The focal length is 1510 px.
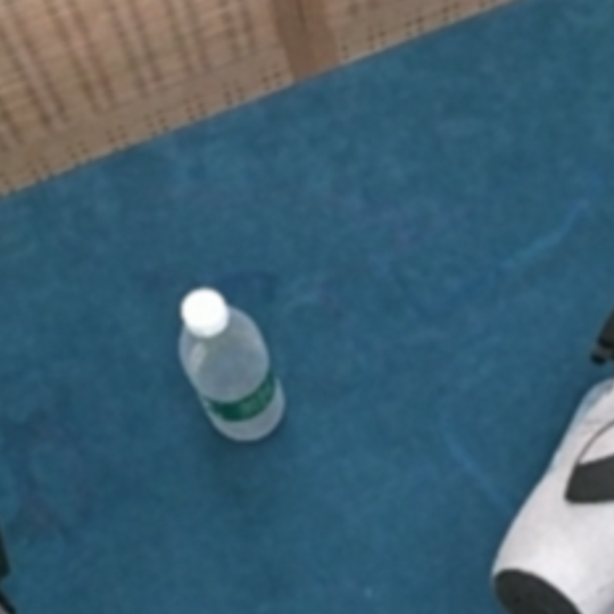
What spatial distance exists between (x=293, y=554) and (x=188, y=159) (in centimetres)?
39.1

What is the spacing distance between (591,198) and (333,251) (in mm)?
239

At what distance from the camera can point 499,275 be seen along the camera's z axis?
1337 mm

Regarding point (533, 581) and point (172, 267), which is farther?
point (172, 267)

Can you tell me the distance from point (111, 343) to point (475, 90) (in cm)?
41.1

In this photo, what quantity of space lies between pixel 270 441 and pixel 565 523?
0.463 m

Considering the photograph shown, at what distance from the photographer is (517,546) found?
0.887 m

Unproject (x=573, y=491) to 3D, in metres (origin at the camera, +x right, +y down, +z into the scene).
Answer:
(0.157, 0.109, 0.882)

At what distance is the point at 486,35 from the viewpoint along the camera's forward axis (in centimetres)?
143.4

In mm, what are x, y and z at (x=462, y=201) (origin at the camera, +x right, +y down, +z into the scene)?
(142, -96, 1369)

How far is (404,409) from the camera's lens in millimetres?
1298

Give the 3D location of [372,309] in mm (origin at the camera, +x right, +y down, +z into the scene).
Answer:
(59, 2, 1338)

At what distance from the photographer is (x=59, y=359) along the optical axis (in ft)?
4.435

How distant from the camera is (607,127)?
1383mm

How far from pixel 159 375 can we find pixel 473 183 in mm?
333

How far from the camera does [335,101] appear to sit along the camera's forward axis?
1424mm

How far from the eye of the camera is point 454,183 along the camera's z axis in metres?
1.377

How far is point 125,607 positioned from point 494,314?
0.403 m

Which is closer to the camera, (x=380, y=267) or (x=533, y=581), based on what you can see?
(x=533, y=581)

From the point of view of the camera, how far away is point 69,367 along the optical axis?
1348 mm
